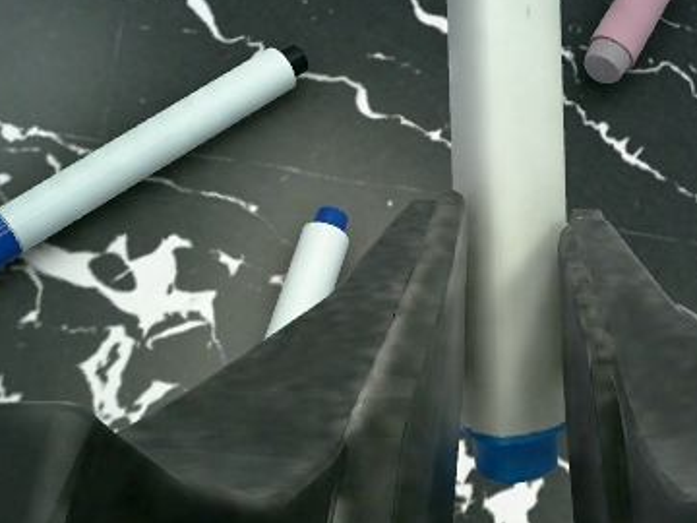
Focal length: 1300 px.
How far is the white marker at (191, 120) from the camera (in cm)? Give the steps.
Physical span ~ 7.1 cm
Endpoints: (11, 229), (303, 54)
Apparent span = sqrt((303 - 11)**2 + (229 - 54)**2) = 340 px
Distance from the camera = focal length * physical span / apparent span = 1300 * 7.1 / 340 = 27.1 cm
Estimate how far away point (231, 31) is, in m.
0.287
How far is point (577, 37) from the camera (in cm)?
31.3
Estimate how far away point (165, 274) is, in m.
0.260
